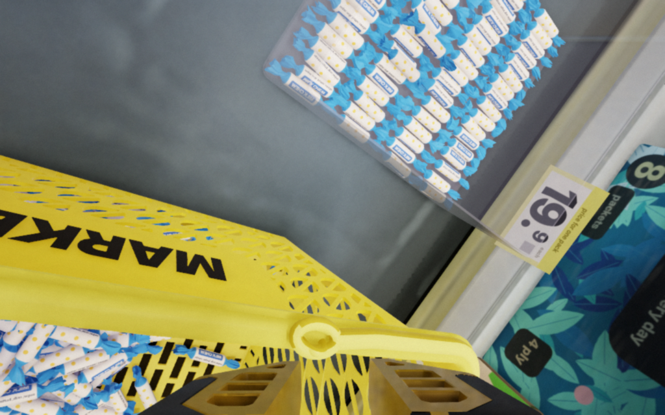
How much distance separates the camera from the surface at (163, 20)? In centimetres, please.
Around 31.6 centimetres.

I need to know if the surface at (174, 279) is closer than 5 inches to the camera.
No.

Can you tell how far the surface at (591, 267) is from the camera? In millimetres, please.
Somewhere near 407 millimetres.

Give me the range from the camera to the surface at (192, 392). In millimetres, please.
98 millimetres from the camera.

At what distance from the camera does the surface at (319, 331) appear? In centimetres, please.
19.5 centimetres from the camera.

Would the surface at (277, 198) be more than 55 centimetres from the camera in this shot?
No.

